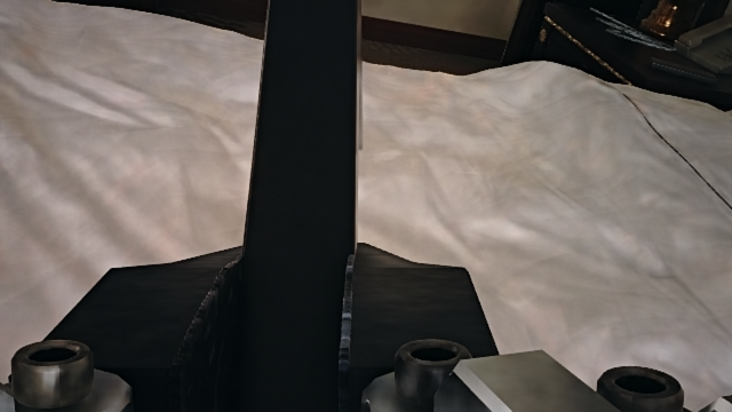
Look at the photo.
For the spot at pixel [558, 301] versus the spot at pixel [143, 361], the deeper object is the spot at pixel [558, 301].
Looking through the camera, the spot at pixel [511, 89] is about 171.6 centimeters away.
In terms of distance to the camera, between the spot at pixel [255, 63] and the spot at pixel [166, 218] the larger belongs to the spot at pixel [255, 63].
distance from the spot at pixel [255, 63] to the spot at pixel [143, 361] is roughly 138.8 centimeters
Of the pair the spot at pixel [709, 393] and the spot at pixel [246, 197], the one farther out is the spot at pixel [246, 197].
